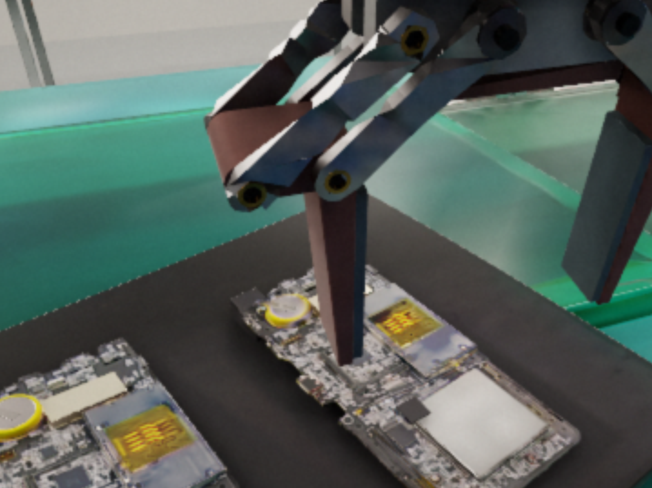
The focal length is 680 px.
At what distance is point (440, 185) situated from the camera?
0.501 metres

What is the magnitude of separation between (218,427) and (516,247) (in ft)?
0.705

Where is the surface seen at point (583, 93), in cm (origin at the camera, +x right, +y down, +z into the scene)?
(30.9, -18.0, 80.3)

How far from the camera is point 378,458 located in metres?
0.251

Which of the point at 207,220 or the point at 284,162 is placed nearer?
the point at 284,162

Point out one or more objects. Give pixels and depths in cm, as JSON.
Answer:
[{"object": "circuit board", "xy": [413, 356], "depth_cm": 29.1}]

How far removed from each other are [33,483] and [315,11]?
19.1 cm

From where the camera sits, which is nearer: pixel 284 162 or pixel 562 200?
pixel 284 162

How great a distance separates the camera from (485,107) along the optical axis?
0.773 meters

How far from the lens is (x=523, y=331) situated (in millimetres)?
313

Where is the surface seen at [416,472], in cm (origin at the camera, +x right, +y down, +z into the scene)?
(3.4, 8.5, 24.5)

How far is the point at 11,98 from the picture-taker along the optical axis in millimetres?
930

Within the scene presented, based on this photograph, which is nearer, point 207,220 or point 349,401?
point 349,401

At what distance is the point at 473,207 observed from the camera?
0.462 meters

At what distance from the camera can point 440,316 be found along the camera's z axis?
1.070ft

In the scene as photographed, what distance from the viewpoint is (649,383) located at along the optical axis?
28.0cm

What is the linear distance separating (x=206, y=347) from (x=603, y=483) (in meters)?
0.182

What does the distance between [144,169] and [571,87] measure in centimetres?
50.6
